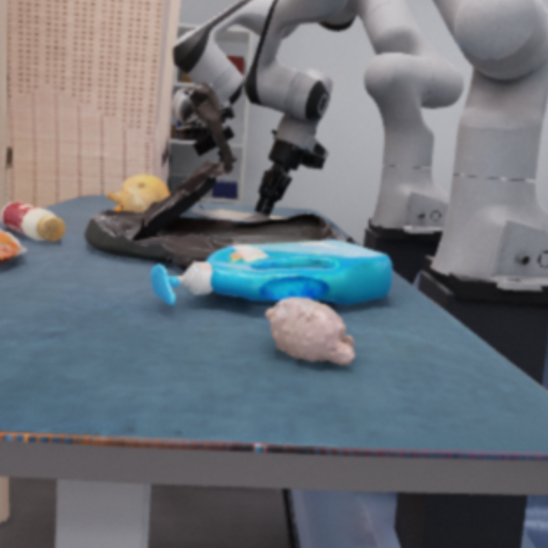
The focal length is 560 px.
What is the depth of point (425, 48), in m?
1.28
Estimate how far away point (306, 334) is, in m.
0.46
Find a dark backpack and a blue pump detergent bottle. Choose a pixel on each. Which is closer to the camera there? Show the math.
Dark backpack: pixel (164, 220), depth ≈ 85.3 cm
Blue pump detergent bottle: pixel (341, 278), depth ≈ 62.5 cm
Comparison: 62.5 < 85.3
Answer: blue pump detergent bottle
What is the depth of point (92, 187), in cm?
171.5
